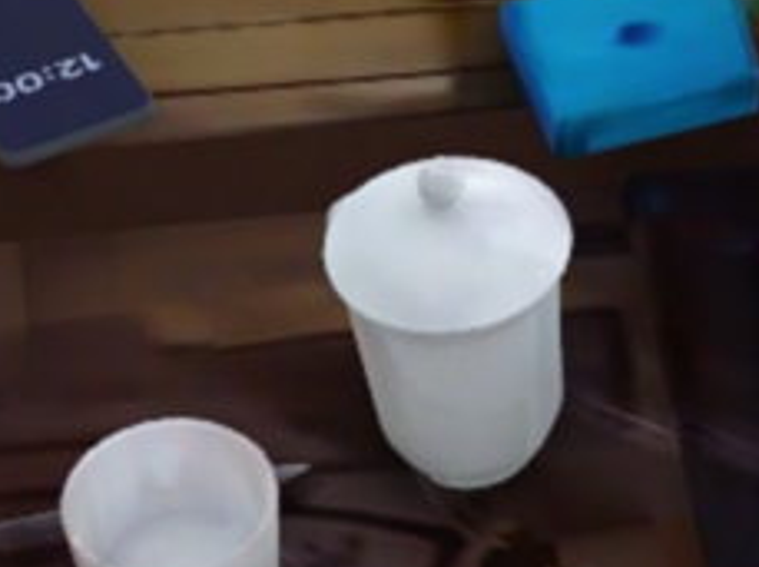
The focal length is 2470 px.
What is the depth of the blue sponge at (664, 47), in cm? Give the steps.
True size ≈ 10.1 cm
Edges: (520, 84), (748, 27)
Size in the image = √((748 − 520)² + (84 − 27)²) = 235 px
Depth = focal length × true size ÷ size in the image = 2470 × 10.1 ÷ 235 = 106.2 cm
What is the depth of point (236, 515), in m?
0.950
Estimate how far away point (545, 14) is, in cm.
106.6
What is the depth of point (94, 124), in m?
1.034
